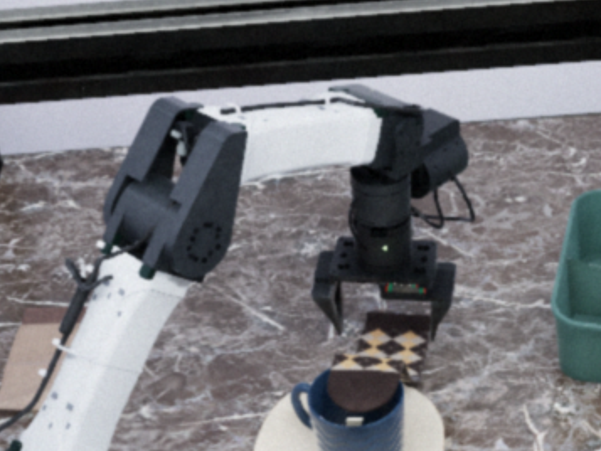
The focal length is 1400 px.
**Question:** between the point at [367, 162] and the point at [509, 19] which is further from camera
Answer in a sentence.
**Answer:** The point at [367, 162] is further away.

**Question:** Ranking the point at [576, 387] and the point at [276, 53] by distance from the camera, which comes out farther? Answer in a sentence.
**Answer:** The point at [576, 387] is more distant.

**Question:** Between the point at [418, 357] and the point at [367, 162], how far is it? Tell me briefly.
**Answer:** roughly 1 foot

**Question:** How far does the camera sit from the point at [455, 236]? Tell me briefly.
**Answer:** 5 feet from the camera.

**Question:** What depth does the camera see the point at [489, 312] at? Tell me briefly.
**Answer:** Roughly 5 feet.

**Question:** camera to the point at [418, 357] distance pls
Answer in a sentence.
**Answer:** It's about 5 feet away.

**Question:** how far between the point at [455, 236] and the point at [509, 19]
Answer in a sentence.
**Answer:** My estimate is 4 feet.

